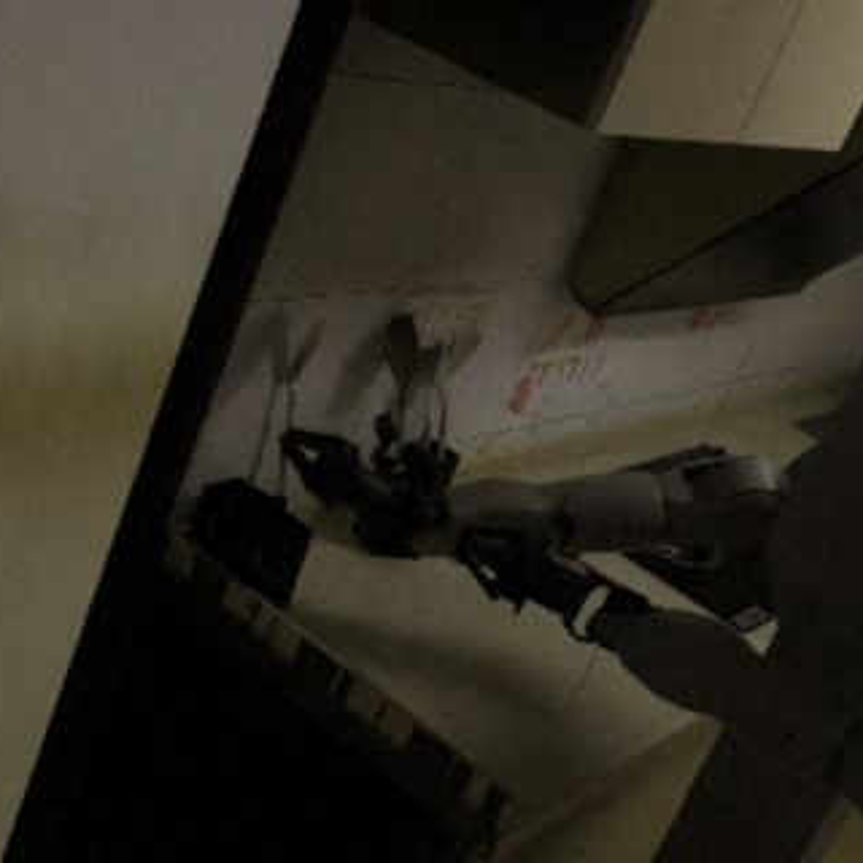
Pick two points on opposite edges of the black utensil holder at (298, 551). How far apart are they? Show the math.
Physical size ≈ 9.8 cm
Edge pixels: (234, 543), (302, 567)
Apparent size = √((302 − 234)² + (567 − 543)²) = 72 px
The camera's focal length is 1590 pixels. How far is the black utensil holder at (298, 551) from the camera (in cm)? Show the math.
Depth = focal length × physical size ÷ apparent size = 1590 × 9.8 ÷ 72 = 216.4 cm
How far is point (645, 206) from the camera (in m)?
2.527
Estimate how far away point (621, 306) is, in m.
2.622
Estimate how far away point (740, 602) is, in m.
2.688
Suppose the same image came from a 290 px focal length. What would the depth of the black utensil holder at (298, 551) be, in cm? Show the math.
Depth = focal length × physical size ÷ apparent size = 290 × 9.8 ÷ 72 = 39.5 cm
